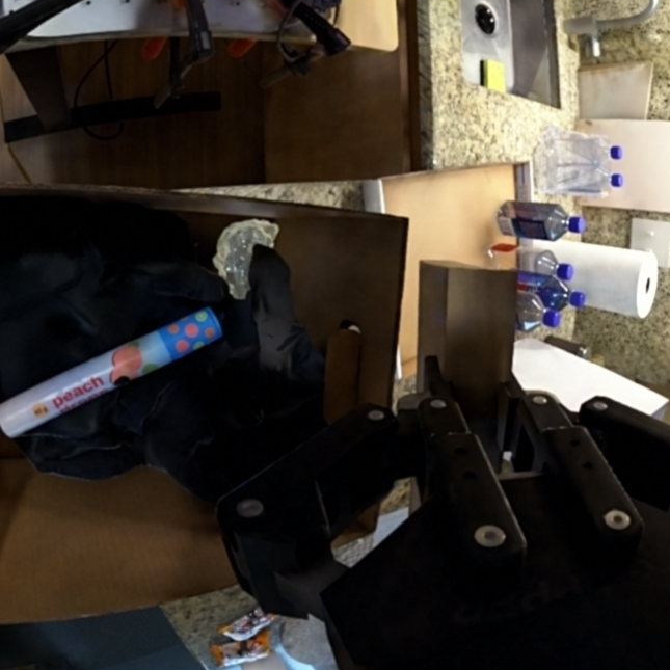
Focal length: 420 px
is the camera less than 0.7 m away from the clear plastic bag at (237, 275)
Yes
For the cutting board at (621, 86) and the colourful candy tube at (19, 411), whose distance to the camera is larger?
The cutting board
what is distance of pixel (558, 472) to the camera
Approximately 0.082 m
Estimate the distance from the camera to pixel (64, 574).
Approximately 0.282 m
How far is pixel (61, 337) from me, looking through this camera?
Approximately 0.345 m
What's the straight distance from the cutting board at (621, 86) over to the clear plastic bag at (237, 275)?
Approximately 1.021 m
From this vantage point, how far off is pixel (100, 456)?
Approximately 0.408 m
Tell me whether pixel (622, 245) is closer to the camera than pixel (350, 344).
No
